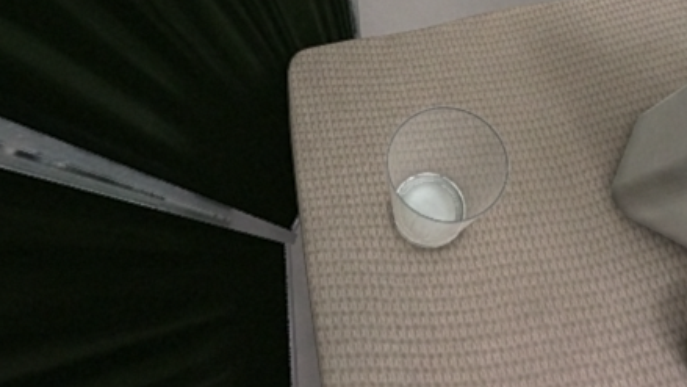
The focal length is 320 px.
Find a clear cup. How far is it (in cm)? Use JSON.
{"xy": [451, 163], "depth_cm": 29.3}
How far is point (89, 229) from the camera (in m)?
0.334
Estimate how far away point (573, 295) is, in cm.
30.3
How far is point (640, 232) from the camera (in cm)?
32.1
